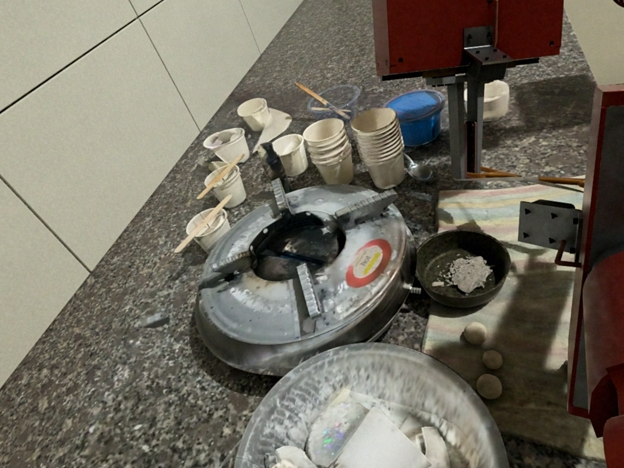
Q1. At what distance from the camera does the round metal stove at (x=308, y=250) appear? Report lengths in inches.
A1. 17.3 inches.

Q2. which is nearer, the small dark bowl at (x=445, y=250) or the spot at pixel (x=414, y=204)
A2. The small dark bowl at (x=445, y=250).

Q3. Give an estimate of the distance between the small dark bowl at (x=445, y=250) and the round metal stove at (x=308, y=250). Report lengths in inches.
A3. 5.5 inches.

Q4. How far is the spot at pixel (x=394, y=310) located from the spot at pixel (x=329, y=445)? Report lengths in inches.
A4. 5.0 inches.

